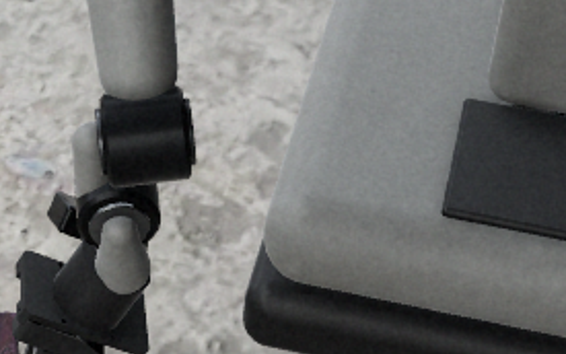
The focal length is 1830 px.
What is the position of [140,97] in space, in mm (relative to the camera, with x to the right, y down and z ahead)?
(-94, -52, 1207)

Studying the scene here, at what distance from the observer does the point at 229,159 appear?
1.786 meters

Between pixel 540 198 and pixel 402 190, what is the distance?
0.358 feet

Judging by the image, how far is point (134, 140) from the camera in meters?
1.197

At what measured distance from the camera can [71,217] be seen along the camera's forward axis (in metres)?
1.365

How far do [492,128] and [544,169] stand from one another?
0.201 feet

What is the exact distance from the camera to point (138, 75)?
1199 millimetres

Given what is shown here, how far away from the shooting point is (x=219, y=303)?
163.6 centimetres

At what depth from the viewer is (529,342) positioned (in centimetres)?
147.2

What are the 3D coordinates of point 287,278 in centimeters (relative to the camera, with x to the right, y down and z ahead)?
(0.3, 8.4, 149.9)

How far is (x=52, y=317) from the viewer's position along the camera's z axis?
1293 millimetres

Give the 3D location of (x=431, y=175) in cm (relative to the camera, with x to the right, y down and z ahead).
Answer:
(11.9, -0.1, 148.1)

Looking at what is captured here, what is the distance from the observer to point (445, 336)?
1476mm

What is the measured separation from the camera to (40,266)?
1325 mm
